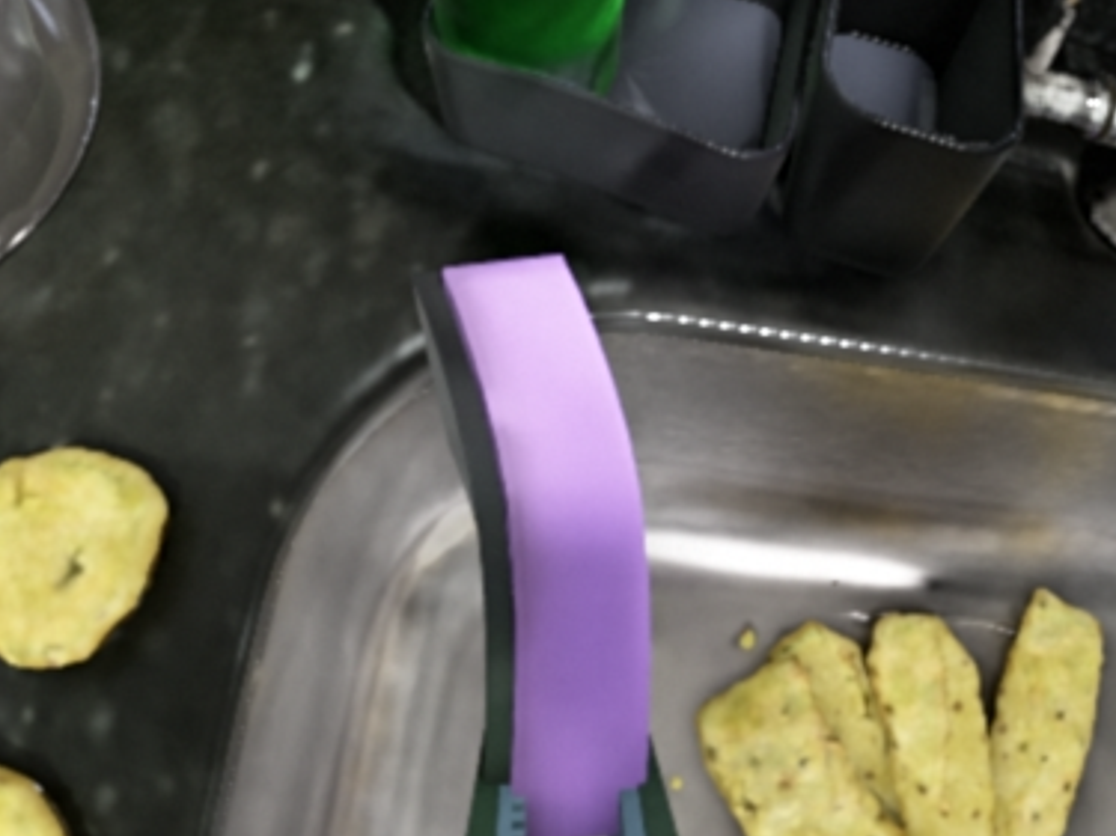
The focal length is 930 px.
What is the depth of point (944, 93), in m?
0.291
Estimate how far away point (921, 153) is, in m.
0.216
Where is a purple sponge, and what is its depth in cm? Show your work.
Position in the image: (528, 456)
Edge pixels: (479, 559), (645, 536)
Size in the image = sqrt((645 - 479)^2 + (559 - 536)^2) = 168 px
Real size: about 2.7 cm
Depth = focal length * real size / size in the image = 930 * 2.7 / 168 = 14.9 cm
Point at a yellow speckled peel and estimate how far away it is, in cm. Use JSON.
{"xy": [781, 760], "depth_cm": 35.5}
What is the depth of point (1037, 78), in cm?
23.9
